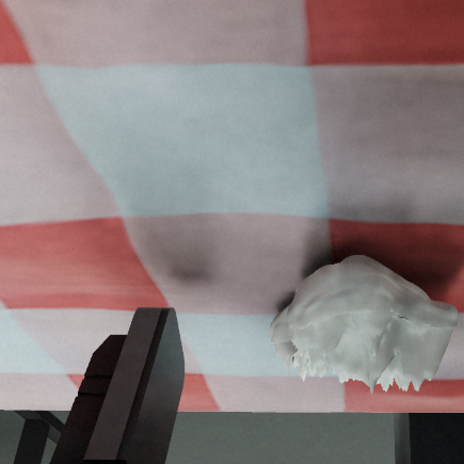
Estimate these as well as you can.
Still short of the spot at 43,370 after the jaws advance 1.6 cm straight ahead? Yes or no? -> Yes.
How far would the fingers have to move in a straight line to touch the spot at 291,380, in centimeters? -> Looks like 6.4 cm.
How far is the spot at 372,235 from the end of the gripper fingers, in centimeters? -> I estimate 2.5 cm.
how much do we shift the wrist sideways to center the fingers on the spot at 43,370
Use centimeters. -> Estimate: 8.4 cm left.
